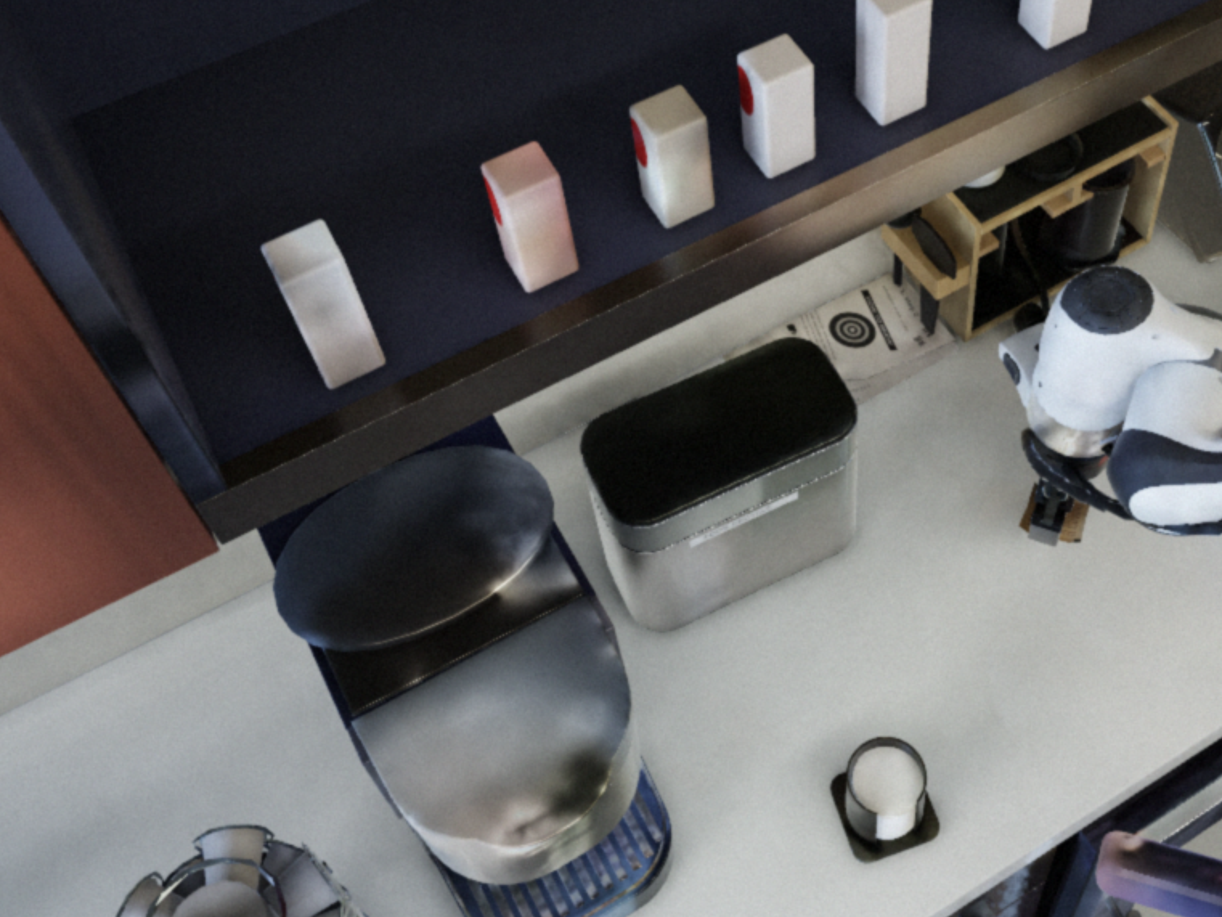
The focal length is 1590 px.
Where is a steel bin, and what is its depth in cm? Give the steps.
Position in the image: (781, 450)
Endpoints: (600, 537), (857, 428)
Size in the image = sqrt((857 - 600)^2 + (537 - 428)^2) = 279 px
True size ≈ 24.9 cm
Depth = focal length * true size / size in the image = 1590 * 24.9 / 279 = 141.9 cm
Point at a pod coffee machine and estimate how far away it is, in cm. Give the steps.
Position in the image: (419, 683)
Endpoints: (358, 755), (614, 631)
Size in the image = sqrt((614 - 358)^2 + (755 - 631)^2) = 284 px
True size ≈ 19.5 cm
Depth = focal length * true size / size in the image = 1590 * 19.5 / 284 = 109.2 cm
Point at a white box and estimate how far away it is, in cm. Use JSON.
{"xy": [1057, 7], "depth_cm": 105.1}
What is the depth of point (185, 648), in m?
1.505
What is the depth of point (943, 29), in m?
1.096
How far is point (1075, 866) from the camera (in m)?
1.500
